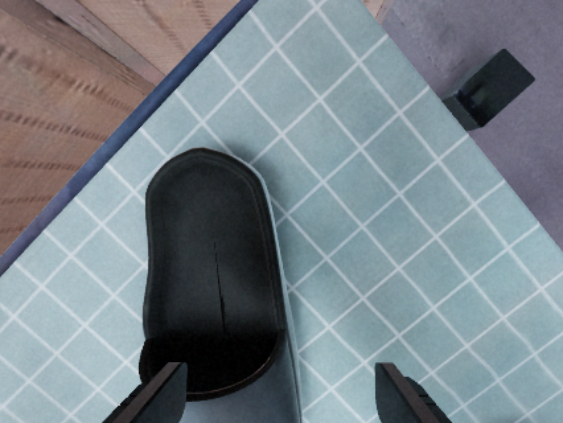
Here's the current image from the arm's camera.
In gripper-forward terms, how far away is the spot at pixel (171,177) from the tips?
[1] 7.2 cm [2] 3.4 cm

2

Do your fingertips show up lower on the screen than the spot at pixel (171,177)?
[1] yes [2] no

1

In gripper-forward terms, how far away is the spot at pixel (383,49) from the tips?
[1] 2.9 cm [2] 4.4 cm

2

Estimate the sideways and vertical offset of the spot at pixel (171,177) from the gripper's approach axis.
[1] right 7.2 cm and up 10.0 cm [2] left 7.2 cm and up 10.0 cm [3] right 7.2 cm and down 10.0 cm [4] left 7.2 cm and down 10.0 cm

2

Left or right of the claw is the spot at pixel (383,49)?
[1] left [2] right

2

